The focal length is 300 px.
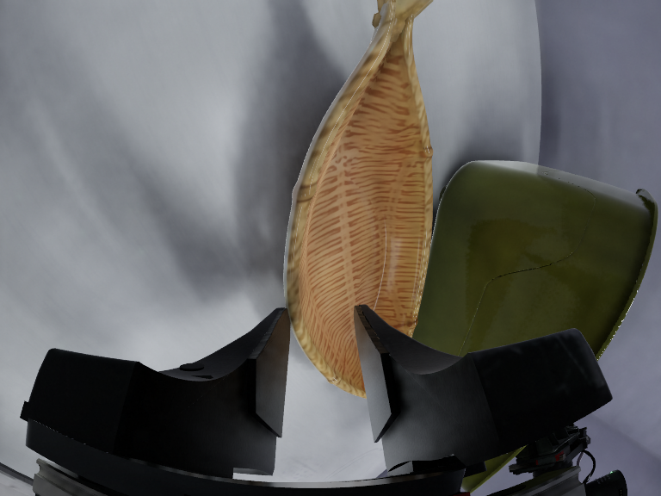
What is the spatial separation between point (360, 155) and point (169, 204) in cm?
9.9

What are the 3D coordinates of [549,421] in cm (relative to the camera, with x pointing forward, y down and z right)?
(2.3, 2.0, 2.5)

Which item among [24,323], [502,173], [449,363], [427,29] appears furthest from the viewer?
[502,173]

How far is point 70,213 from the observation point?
0.290 ft

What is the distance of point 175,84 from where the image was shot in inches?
3.78

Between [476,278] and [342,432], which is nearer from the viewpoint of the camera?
[476,278]

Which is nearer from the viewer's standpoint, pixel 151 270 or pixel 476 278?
pixel 151 270

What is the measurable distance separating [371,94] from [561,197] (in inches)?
5.80

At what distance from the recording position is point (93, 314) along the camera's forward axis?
0.354 ft

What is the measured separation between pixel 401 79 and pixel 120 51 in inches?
4.54

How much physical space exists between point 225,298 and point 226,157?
74mm

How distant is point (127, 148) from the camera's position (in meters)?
0.095

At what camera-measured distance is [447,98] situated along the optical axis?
0.637 ft

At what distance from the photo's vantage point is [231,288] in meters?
0.152

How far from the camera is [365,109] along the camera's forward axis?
127mm

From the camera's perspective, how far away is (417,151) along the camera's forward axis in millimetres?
149

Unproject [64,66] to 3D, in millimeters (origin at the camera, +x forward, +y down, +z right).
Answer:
(64, -68, -100)

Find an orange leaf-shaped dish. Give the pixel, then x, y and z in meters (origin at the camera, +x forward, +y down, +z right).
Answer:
(370,241), at (0.194, -0.004, 0.026)
